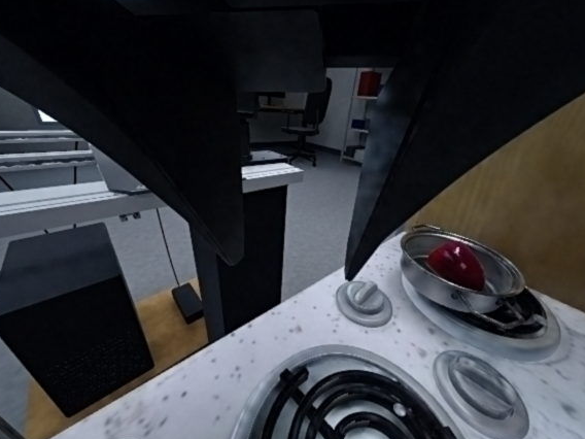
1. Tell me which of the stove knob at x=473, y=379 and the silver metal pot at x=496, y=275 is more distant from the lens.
The silver metal pot
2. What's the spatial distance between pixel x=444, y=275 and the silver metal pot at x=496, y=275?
6 cm
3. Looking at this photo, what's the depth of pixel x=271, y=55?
7 cm
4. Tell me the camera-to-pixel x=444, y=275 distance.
21 cm
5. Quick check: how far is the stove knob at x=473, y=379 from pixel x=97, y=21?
24 cm
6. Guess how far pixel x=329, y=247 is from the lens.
139 cm
